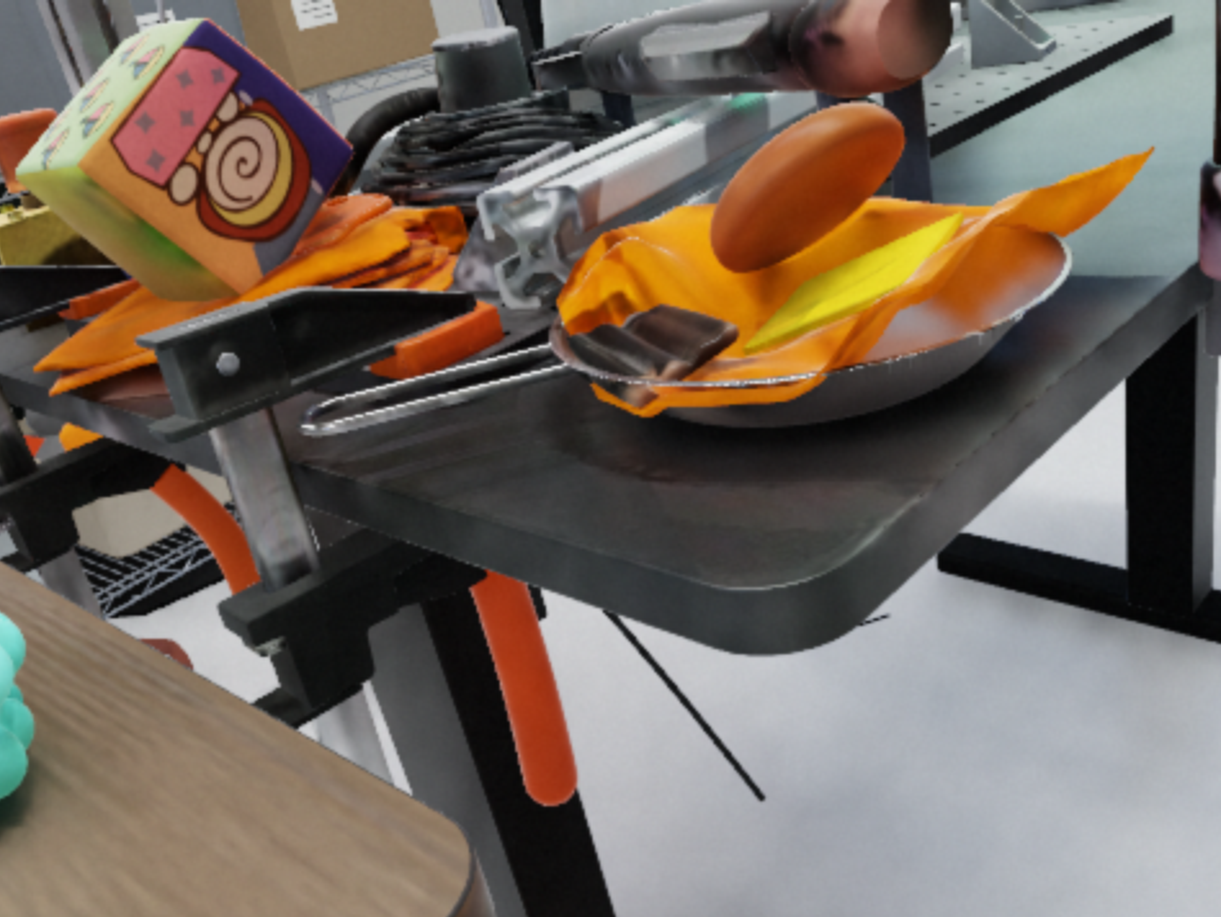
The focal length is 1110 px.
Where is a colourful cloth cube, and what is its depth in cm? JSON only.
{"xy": [222, 140], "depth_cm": 40.7}
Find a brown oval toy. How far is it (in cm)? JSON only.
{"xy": [776, 227], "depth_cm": 31.6}
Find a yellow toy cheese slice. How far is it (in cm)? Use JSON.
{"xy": [838, 300], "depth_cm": 28.6}
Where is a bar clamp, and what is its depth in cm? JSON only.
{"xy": [307, 341], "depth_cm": 31.9}
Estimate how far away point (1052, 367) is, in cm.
27.4
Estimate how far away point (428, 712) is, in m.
0.53
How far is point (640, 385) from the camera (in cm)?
26.2
